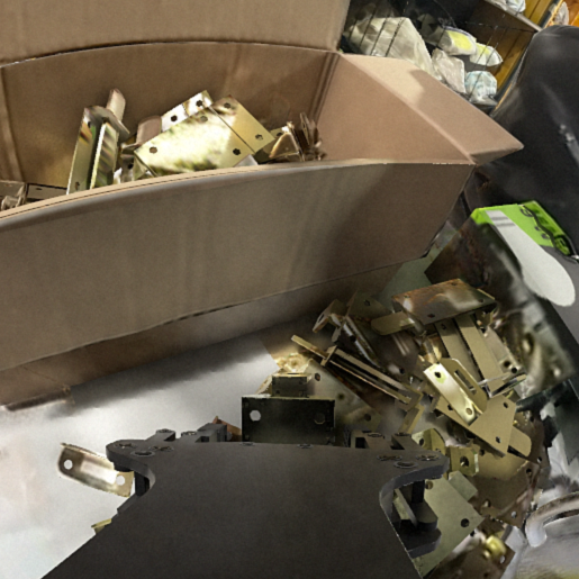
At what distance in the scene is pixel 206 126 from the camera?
0.188m

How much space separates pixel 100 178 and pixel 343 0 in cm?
19.0

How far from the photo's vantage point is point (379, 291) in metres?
0.251

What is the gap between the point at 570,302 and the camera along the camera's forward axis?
18.6 centimetres

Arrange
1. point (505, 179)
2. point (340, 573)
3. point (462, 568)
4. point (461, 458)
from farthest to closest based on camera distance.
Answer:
point (505, 179), point (461, 458), point (462, 568), point (340, 573)

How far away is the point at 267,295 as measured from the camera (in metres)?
0.159

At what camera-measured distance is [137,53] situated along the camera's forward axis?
166 mm

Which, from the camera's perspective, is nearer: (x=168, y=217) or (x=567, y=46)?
(x=168, y=217)

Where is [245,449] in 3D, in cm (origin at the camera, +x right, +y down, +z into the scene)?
(-1.2, 4.3, 9.5)

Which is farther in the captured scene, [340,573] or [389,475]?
[389,475]

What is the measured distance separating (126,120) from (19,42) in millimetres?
84

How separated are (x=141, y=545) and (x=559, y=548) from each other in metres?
0.227

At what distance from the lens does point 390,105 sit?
0.196 meters

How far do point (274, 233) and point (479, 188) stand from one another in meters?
0.233

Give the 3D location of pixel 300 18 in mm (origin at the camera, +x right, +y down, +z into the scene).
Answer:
(6, -172, 194)

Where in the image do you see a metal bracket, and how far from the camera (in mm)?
(88, 466), 146 mm

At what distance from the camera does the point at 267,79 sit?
0.218 m

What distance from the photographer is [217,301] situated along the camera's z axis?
146mm
